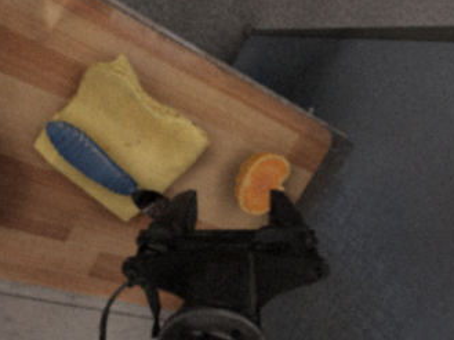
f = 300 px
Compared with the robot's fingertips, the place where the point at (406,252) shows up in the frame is lower.
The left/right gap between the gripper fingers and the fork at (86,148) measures 109 millimeters left.
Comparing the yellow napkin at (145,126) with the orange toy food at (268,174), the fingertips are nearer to the orange toy food.
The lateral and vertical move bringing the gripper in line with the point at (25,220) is 175 millimeters left and 34 millimeters down.
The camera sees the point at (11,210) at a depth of 245 millimeters.
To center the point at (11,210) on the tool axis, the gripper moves 182 millimeters left and 23 millimeters down.
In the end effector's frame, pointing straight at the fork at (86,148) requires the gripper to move up.
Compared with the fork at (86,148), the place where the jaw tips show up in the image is lower.
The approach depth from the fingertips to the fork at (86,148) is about 20 millimeters.
